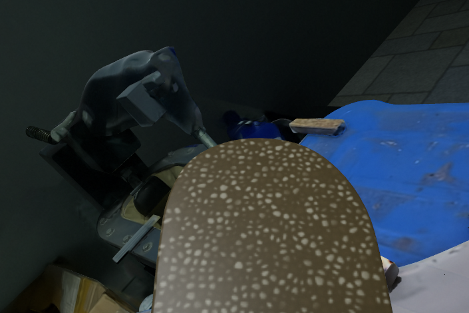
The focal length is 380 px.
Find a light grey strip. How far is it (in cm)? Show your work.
Pixel: (150, 224)
Opposite edges: (115, 261), (156, 215)
Size in pixels = √((156 - 115)² + (261 - 215)²) = 62 px
Physical size ≈ 9.4 cm
Depth = focal length · physical size / size in pixels = 380 · 9.4 / 62 = 57.6 cm
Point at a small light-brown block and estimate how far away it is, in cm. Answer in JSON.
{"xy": [332, 128], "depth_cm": 32.9}
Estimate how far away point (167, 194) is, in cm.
80.0
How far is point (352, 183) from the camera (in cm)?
28.6
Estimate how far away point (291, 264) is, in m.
0.107
